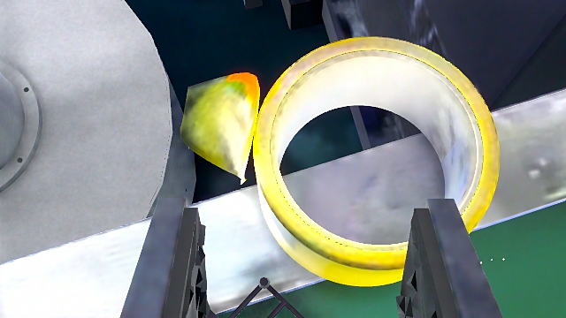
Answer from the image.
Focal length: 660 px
i need the depth for the yellow tape roll at [409, 87]
A rough figure will do. About 28 cm.
Give me the range from the camera to the surface at [554, 73]. A rough figure will do. About 57 cm.
Judge whether the surface at [163, 203] lies more than 7 cm away from the camera. Reply YES or NO. YES.
How far back from the surface at [337, 307] is the surface at [358, 2] along the optical axis? A rough figure will do. About 75 cm.
The surface at [429, 172] — depth? A rough figure will do. About 30 cm.
What is the true 3D distance from the yellow tape roll at [409, 87] to the surface at [337, 307]? A rough figure will do. About 10 cm.
What's the camera's distance to the surface at [394, 215]? A rough figure will do. About 29 cm.
